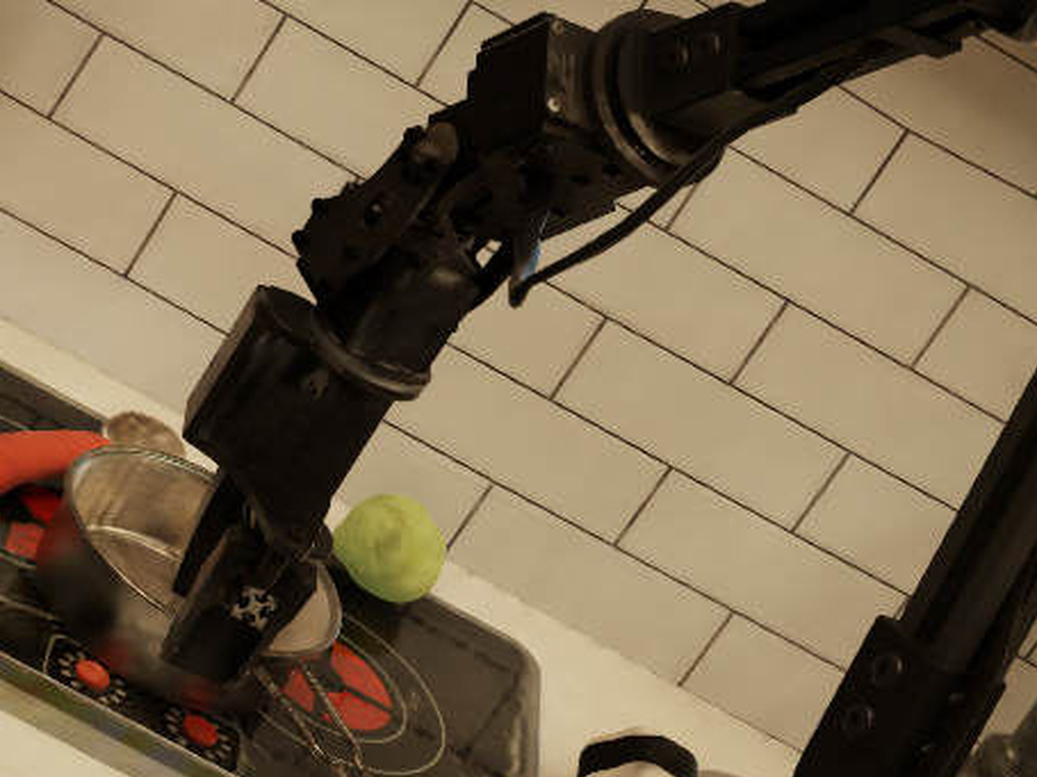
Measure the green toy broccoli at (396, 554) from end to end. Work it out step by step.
Real span ≈ 3.8 cm
Endpoints: (359, 503), (426, 594)
Apparent span = √((426 − 359)² + (594 − 503)²) = 113 px
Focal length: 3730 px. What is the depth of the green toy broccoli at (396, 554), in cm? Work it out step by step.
Depth = focal length × real span / apparent span = 3730 × 3.8 / 113 = 125.4 cm
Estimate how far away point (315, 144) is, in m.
1.260
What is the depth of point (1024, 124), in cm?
124.1
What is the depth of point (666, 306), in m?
1.278
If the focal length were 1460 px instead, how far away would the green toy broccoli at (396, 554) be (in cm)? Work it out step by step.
Depth = focal length × real span / apparent span = 1460 × 3.8 / 113 = 49.1 cm
